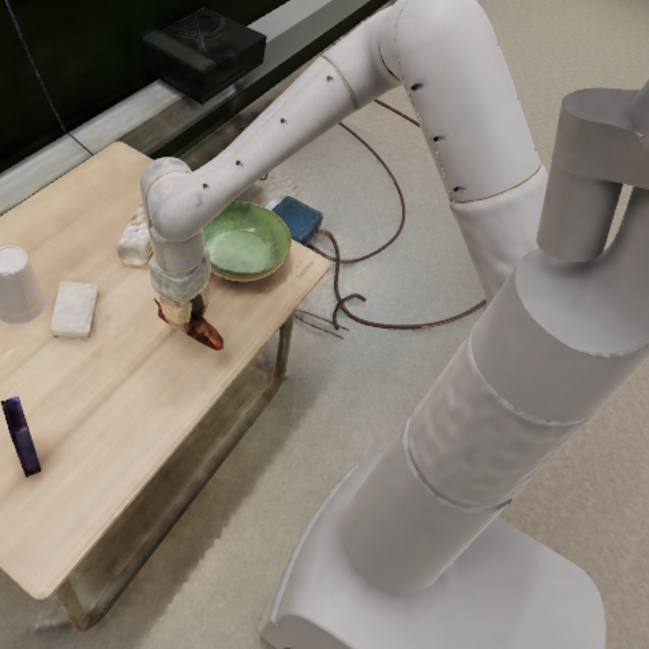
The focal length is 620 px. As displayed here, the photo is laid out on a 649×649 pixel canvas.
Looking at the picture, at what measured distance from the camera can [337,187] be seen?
7.046ft

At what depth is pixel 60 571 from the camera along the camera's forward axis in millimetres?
841

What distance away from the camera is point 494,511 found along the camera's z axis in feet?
2.64

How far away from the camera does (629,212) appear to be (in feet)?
1.65

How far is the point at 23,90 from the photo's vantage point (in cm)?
129.7

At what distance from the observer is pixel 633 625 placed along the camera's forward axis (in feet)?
4.81

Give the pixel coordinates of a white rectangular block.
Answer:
(68, 318)

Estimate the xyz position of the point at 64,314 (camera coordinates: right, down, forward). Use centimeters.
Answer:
(-46.0, -1.9, 105.4)

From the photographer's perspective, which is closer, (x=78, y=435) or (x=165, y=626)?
(x=78, y=435)

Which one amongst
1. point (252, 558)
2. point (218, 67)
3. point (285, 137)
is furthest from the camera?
point (218, 67)

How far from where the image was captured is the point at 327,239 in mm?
1982

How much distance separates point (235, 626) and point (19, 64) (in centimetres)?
126.2

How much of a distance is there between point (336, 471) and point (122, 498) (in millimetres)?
687

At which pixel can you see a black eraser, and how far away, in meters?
(18,439), 0.811 meters

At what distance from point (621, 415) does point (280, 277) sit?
1103 millimetres

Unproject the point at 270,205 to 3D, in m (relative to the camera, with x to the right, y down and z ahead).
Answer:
(-0.175, -0.389, 1.965)

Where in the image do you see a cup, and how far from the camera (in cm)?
(21, 296), 100.3 cm

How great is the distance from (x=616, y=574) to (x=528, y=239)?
3.642 ft

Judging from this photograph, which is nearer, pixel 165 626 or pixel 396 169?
pixel 165 626

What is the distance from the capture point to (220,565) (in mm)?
1331
